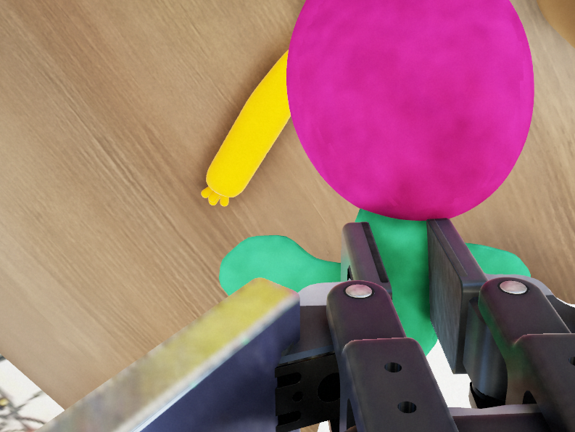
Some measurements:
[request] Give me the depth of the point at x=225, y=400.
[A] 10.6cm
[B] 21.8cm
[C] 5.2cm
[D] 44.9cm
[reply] A
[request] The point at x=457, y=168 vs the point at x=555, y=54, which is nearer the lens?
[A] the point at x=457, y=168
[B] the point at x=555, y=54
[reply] A
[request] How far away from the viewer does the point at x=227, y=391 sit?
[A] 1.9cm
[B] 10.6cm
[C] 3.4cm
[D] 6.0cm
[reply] B
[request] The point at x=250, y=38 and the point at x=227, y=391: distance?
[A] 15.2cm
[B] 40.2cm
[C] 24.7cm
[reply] C
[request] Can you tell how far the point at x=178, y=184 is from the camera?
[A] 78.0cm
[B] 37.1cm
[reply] B
